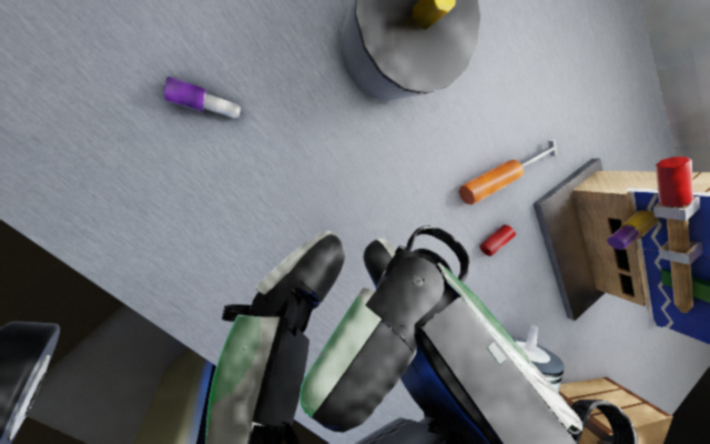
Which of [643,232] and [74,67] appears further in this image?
[643,232]

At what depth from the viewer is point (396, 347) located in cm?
6.9

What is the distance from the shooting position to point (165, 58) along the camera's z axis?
0.623ft

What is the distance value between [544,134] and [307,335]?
0.340 meters

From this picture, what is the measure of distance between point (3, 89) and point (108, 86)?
0.052 m

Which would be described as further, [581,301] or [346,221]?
[581,301]

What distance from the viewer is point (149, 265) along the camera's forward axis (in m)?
0.210

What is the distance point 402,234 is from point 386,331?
0.699 ft

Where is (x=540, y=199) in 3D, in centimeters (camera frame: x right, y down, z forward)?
(22.2, -2.7, 33.2)

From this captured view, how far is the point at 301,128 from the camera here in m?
0.228

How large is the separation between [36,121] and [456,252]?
259mm

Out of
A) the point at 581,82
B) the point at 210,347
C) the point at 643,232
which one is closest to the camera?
the point at 210,347

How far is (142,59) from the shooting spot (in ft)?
0.610

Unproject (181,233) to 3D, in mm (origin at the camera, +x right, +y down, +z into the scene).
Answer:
(-133, 9, 213)

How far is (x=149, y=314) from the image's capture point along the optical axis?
0.709ft

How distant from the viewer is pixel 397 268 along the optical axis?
8.1 centimetres

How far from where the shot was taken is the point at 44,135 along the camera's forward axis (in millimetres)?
177
